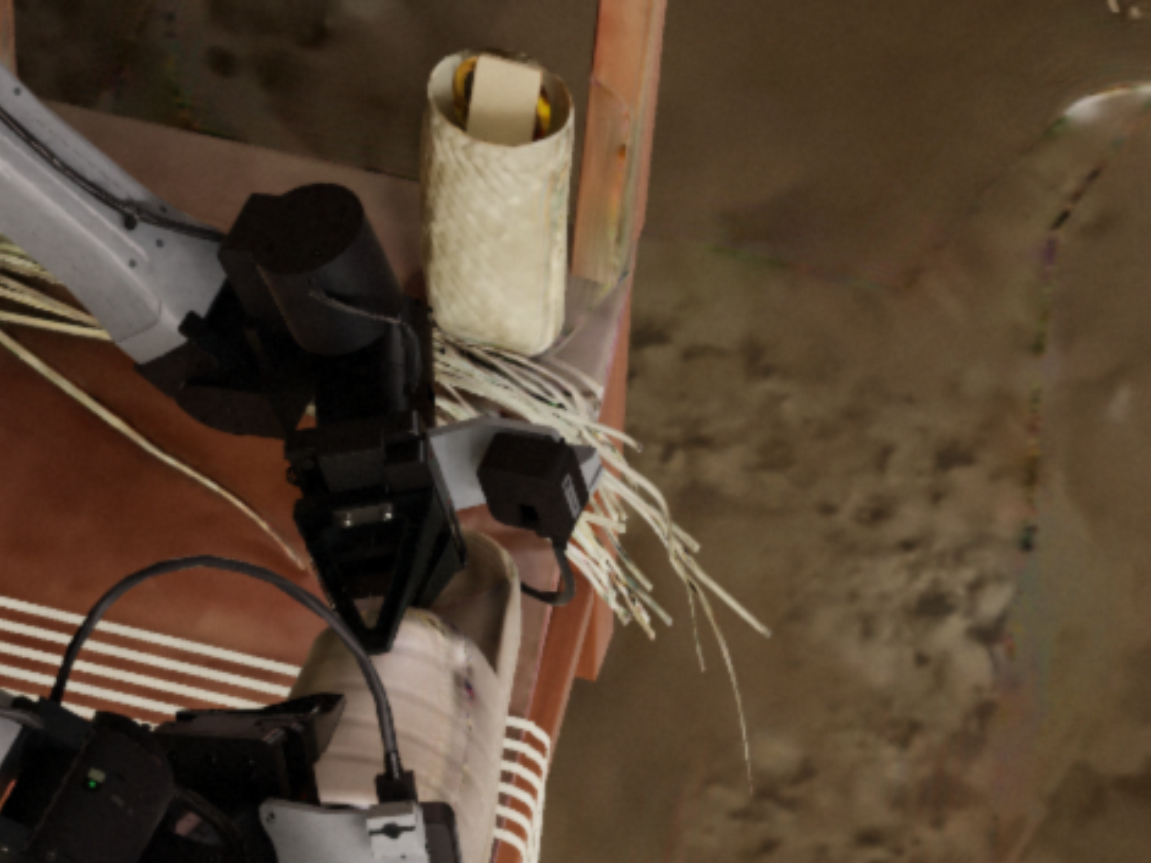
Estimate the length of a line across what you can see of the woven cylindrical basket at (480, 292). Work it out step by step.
Actual size ≈ 7.6 cm
Opposite edges: (420, 198), (566, 206)
Size in pixels = √((566 − 420)² + (206 − 198)²) = 146 px
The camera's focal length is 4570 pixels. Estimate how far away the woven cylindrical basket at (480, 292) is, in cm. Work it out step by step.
Depth = focal length × actual size ÷ size in pixels = 4570 × 7.6 ÷ 146 = 237.9 cm
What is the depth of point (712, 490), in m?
2.912
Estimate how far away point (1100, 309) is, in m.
2.973
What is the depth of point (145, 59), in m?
3.115
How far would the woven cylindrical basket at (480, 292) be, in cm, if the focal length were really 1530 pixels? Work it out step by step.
Depth = focal length × actual size ÷ size in pixels = 1530 × 7.6 ÷ 146 = 79.6 cm
